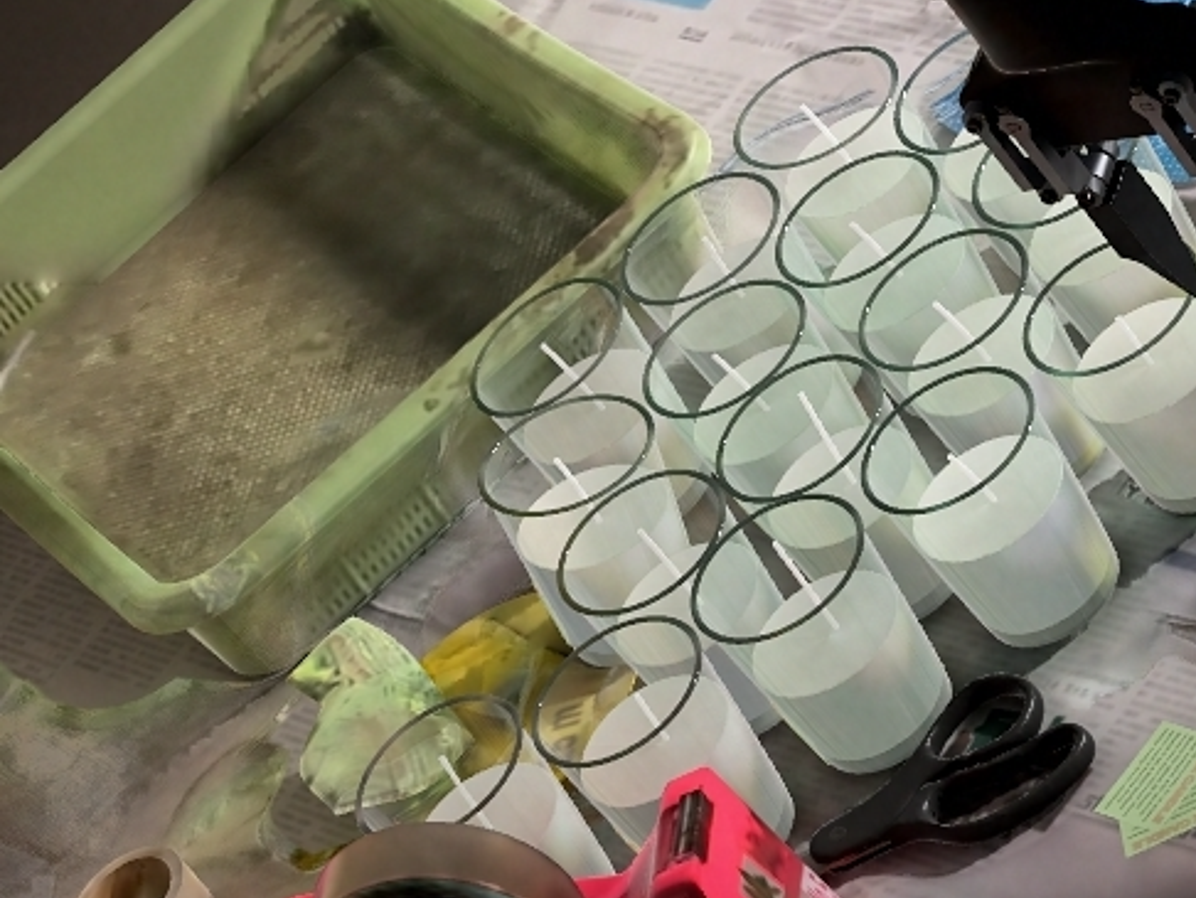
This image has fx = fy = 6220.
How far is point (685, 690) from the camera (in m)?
2.221
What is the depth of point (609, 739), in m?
2.224
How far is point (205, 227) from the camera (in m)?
2.701
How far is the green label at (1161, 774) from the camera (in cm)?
229.2
